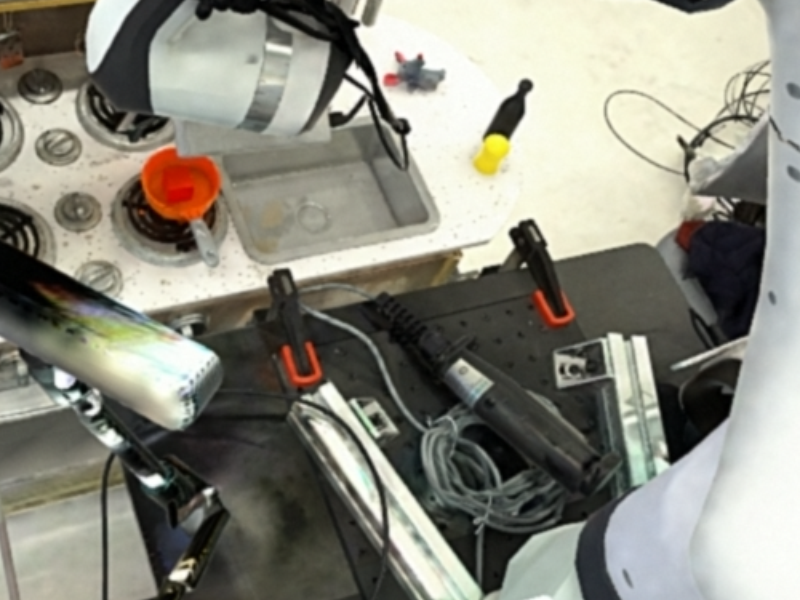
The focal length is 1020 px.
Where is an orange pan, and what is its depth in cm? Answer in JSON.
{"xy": [152, 175], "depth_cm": 117.5}
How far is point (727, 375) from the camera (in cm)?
81.6
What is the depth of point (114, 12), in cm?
67.2
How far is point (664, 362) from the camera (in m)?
0.996
